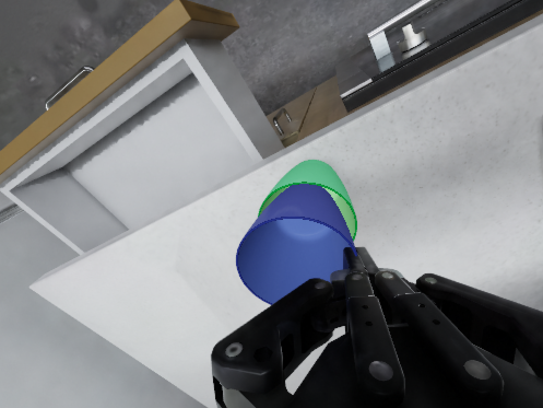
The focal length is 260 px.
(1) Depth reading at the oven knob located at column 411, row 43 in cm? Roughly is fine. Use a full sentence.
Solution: The oven knob located at column 411, row 43 appears at a camera distance of 33 centimetres.
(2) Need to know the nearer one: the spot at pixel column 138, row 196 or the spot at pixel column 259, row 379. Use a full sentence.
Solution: In this photo, of the spot at pixel column 138, row 196 and the spot at pixel column 259, row 379, the one closer to the camera is the spot at pixel column 259, row 379.
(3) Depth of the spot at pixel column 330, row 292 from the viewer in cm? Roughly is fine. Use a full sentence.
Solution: The range from the camera to the spot at pixel column 330, row 292 is 11 centimetres.
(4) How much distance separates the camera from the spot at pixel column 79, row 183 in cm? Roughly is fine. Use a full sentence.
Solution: In camera coordinates, the spot at pixel column 79, row 183 has a depth of 55 centimetres.
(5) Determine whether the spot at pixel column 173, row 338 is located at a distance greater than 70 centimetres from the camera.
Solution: no
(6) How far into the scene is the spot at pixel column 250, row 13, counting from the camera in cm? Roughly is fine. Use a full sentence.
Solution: The camera is separated from the spot at pixel column 250, row 13 by 94 centimetres.
